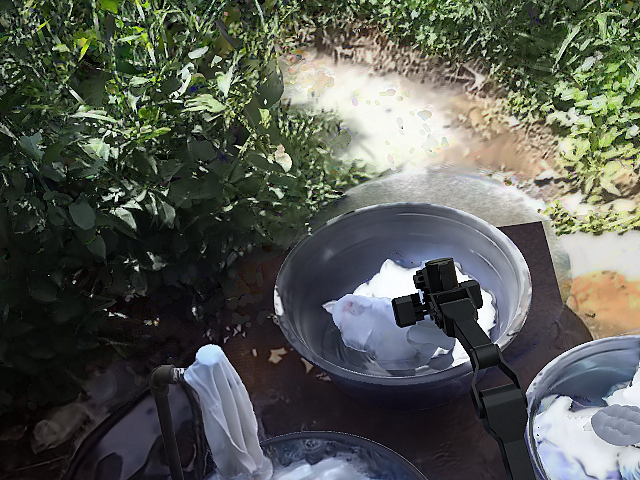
Q1. The wash basin near column 320, row 447 — depth?
A1. 1.74 metres.

Q2. At what distance from the camera does the spot at pixel column 619, row 453 appear?
A2. 1.78 metres.

Q3. Compute the depth of the water tap near column 156, row 376 in camera coordinates.
A3. 1.44 metres.

Q4. What is the Euclidean distance between the draped cloth near column 239, row 427 and the wash basin near column 320, row 447?
A4. 0.29 metres.

Q5. Using depth, how far is the water tap near column 156, row 376 from the spot at pixel column 619, row 453?
A5. 0.93 metres.

Q6. Can you tell if the draped cloth near column 239, row 427 is more than 3.7 metres away from the camera? Reply YES or NO.
A6. NO.

Q7. Along the viewing direction, how far away is the spot at pixel column 505, row 304?
A7. 2.04 metres.

Q8. Who's farther from the camera here, the spot at pixel column 224, row 381 or the spot at pixel column 471, row 271?
A8. The spot at pixel column 471, row 271.

